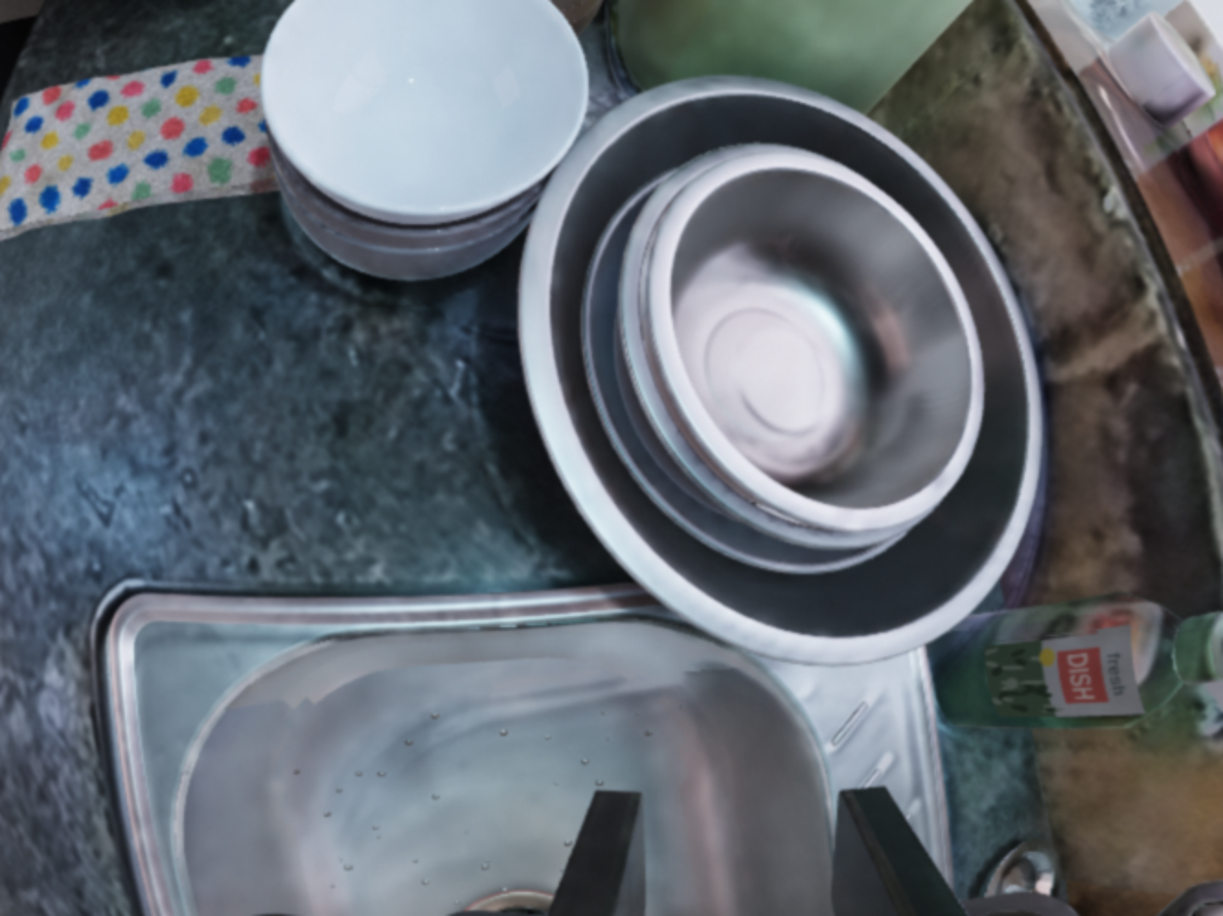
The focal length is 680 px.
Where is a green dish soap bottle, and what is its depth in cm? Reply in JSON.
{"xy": [997, 685], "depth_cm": 30.5}
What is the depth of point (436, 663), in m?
0.372
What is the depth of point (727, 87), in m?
0.322
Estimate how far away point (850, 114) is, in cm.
35.8
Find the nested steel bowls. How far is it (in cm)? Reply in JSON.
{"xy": [749, 287], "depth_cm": 35.1}
